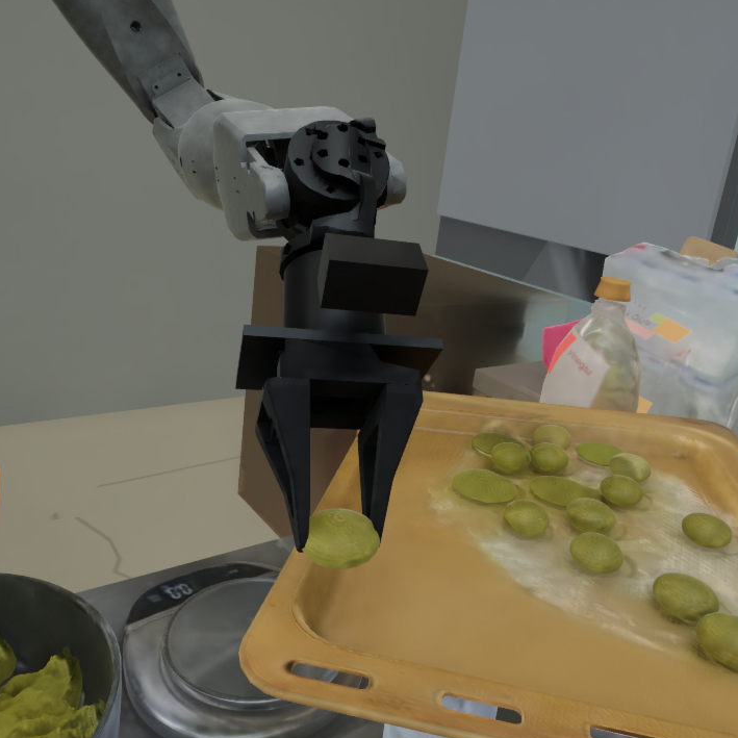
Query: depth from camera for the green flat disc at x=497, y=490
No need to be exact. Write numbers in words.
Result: Twenty-two inches.
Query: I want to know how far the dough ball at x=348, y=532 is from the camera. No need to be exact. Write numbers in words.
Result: Thirteen inches.
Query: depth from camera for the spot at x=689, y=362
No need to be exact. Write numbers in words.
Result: Thirty-nine inches.
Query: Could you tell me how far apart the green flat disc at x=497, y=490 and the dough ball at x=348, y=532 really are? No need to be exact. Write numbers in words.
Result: Ten inches.
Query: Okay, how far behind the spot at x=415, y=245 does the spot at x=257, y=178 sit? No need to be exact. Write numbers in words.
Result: Four inches.
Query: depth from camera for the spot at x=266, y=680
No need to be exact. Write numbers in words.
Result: Twelve inches.
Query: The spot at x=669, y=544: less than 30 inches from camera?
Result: Yes.
